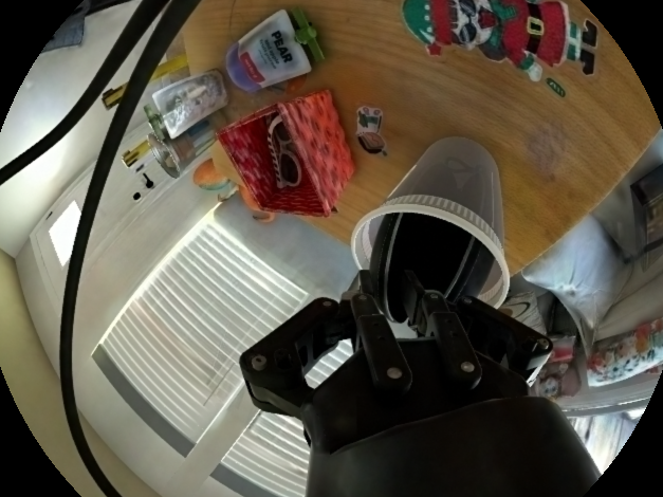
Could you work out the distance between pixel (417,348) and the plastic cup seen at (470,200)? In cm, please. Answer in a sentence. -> It comes to 9.2 cm.
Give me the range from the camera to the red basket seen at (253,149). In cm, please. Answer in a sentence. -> It's 29.8 cm away.
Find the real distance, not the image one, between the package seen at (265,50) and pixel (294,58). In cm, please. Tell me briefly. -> About 3.6 cm, straight-line.
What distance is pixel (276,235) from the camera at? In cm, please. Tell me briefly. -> Maybe 126.8 cm.
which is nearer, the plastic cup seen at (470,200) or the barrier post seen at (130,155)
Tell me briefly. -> the plastic cup
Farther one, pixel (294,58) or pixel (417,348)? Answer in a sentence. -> Pixel (294,58) is deeper.
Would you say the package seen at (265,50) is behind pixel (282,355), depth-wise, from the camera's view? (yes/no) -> Yes.
